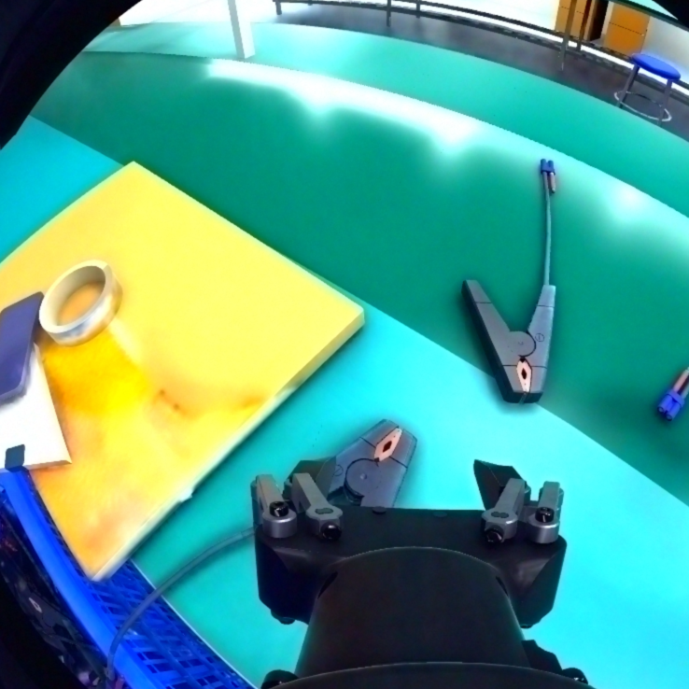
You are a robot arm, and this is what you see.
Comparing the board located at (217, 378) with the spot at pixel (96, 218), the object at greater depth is the spot at pixel (96, 218).
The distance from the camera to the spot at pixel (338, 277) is 0.414 m.
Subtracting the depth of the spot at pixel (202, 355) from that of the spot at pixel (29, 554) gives 0.151 m.
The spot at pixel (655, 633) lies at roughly 0.205 m from the camera.
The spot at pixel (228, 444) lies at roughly 0.308 m from the camera.
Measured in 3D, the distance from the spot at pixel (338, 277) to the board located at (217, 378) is 0.154 m.
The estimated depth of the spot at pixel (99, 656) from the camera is 0.430 m.
